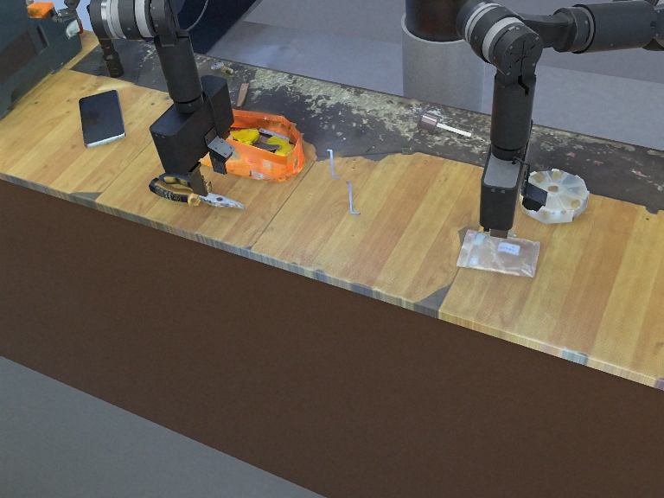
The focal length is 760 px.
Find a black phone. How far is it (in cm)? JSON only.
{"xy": [102, 125], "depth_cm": 140.0}
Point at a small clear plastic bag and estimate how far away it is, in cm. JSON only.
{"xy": [495, 260], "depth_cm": 109.5}
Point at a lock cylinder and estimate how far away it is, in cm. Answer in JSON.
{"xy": [426, 119], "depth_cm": 129.4}
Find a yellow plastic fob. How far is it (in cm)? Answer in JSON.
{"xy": [240, 134], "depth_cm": 132.2}
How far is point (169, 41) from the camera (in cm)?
100.2
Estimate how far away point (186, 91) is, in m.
1.05
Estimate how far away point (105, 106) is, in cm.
144.1
